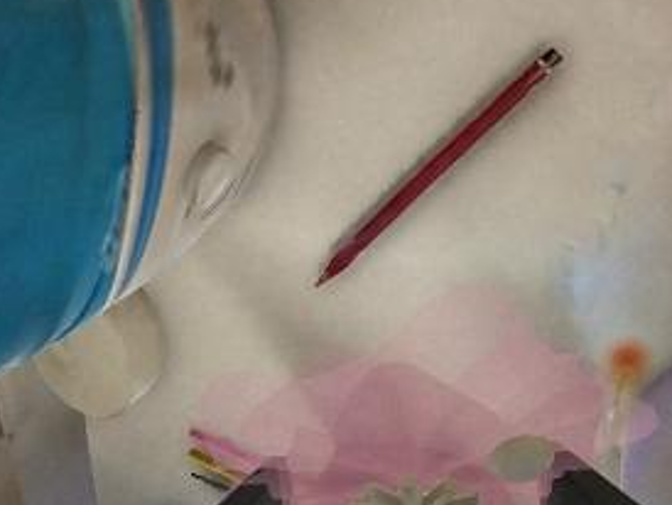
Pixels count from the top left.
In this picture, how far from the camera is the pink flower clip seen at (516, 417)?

3.3in

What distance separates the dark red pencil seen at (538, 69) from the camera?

8.0in

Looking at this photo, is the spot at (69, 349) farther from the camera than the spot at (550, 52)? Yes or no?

Yes

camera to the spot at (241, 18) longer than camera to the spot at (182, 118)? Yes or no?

Yes

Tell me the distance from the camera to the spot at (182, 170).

7.5in

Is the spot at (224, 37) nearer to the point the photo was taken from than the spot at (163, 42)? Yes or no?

No

